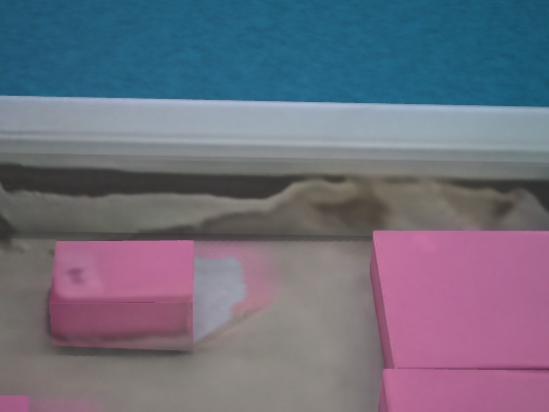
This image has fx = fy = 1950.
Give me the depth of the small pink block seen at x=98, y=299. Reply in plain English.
Roughly 32.9 inches from the viewpoint.
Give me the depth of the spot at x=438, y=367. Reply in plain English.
Roughly 32.2 inches from the viewpoint.
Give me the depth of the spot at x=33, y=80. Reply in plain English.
Roughly 82.8 inches from the viewpoint.
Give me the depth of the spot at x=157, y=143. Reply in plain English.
Roughly 35.8 inches from the viewpoint.
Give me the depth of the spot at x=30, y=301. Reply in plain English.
Roughly 34.4 inches from the viewpoint.
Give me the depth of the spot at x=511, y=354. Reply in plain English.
Roughly 32.5 inches from the viewpoint.
